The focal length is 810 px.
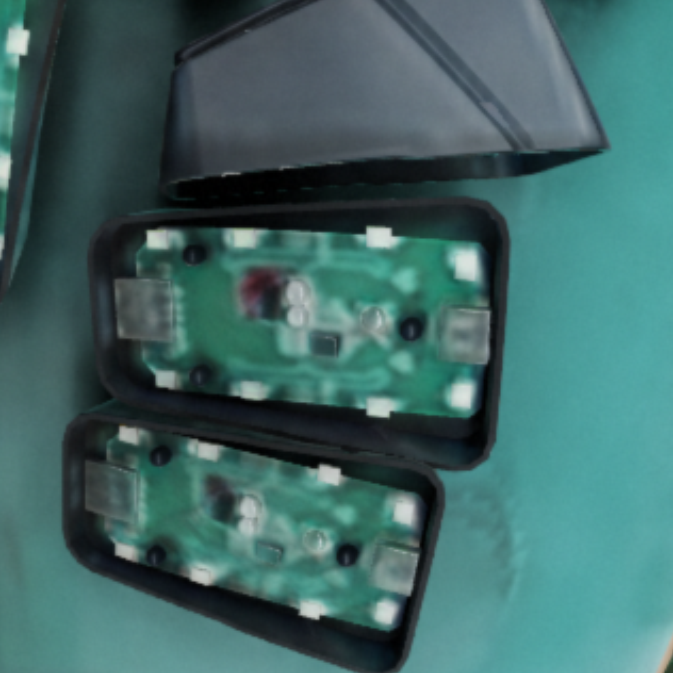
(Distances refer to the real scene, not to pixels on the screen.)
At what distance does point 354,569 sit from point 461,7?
9.4 cm

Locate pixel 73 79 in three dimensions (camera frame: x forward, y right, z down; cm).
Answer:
(13.7, -4.7, -4.8)

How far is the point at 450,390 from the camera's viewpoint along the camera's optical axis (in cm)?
12.7

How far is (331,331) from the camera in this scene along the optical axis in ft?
0.42

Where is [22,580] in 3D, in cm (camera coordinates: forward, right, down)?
(16.5, -7.0, 5.4)

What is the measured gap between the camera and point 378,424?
5.32 inches

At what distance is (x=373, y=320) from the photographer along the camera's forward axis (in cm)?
12.6

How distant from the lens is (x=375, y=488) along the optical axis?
0.13 meters

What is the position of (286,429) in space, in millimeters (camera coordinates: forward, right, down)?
(132, -8, 15)

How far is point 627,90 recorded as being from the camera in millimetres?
154

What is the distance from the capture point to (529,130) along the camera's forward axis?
0.369 ft

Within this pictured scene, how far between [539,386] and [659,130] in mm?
60

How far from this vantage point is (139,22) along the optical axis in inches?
5.37

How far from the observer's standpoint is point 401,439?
5.19 inches
